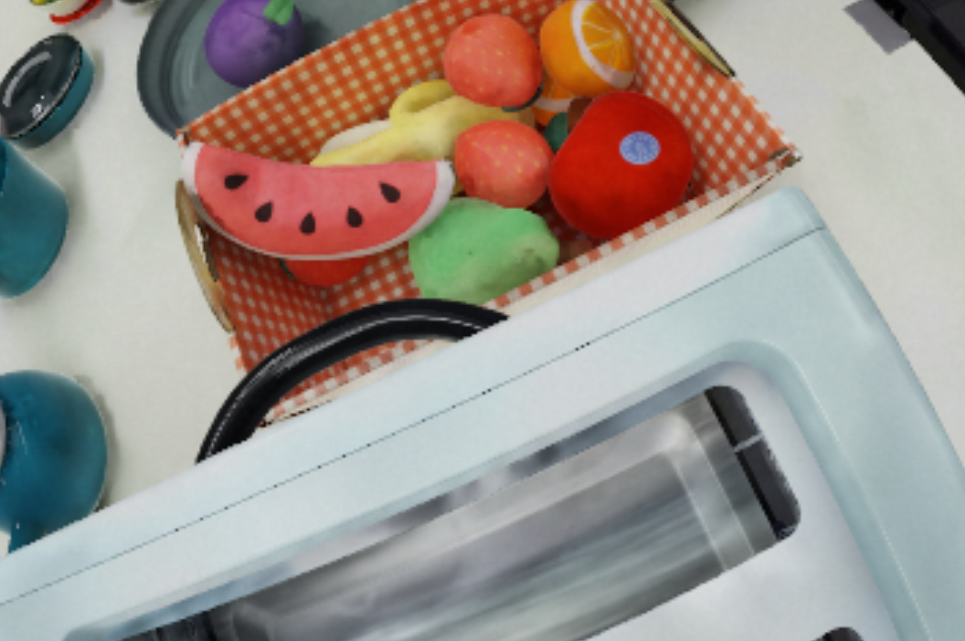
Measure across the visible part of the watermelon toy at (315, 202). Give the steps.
Actual span: about 4.5 cm
Endpoints: (311, 259), (318, 167)
Span in pixels = sqrt((318 - 311)^2 + (259 - 167)^2) = 92 px
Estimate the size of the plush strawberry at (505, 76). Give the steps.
Actual span: about 5.8 cm
Endpoints: (458, 28), (533, 104)
Span in pixels = sqrt((533 - 458)^2 + (104 - 28)^2) = 107 px
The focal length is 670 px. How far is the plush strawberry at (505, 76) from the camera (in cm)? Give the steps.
Depth = focal length * actual span / span in pixels = 670 * 5.8 / 107 = 36.3 cm
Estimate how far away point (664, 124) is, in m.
0.308
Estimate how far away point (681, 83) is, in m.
0.322
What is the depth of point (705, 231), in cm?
16.1
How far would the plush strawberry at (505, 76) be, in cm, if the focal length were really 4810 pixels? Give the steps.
Depth = focal length * actual span / span in pixels = 4810 * 5.8 / 107 = 260.7 cm
